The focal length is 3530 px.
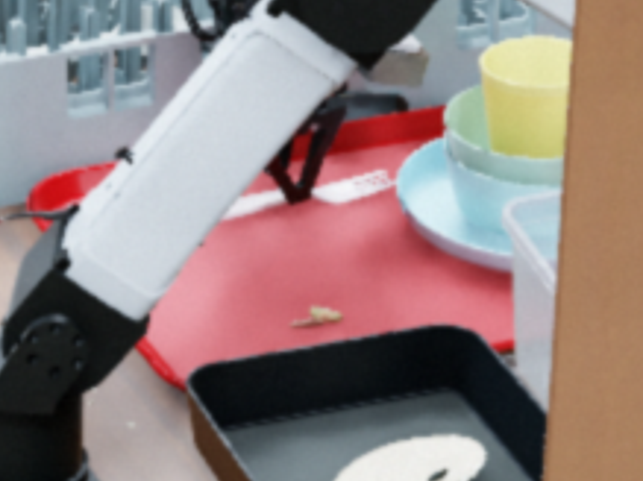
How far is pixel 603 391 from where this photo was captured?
4.380ft

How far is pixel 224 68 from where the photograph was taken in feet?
5.883

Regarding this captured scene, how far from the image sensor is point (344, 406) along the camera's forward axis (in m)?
2.077

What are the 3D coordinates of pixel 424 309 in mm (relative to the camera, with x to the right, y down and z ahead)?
(64, 43, 2183)

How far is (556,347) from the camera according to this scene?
1316 millimetres

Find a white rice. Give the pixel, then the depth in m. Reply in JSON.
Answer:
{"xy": [400, 476], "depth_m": 1.989}

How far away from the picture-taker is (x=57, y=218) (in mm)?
1868

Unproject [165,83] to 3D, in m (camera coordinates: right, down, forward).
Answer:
(-0.101, -0.102, 2.301)

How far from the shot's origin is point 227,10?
7.196 feet

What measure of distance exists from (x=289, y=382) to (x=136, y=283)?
0.772ft

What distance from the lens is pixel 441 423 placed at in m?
2.066

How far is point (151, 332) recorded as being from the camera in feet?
7.028
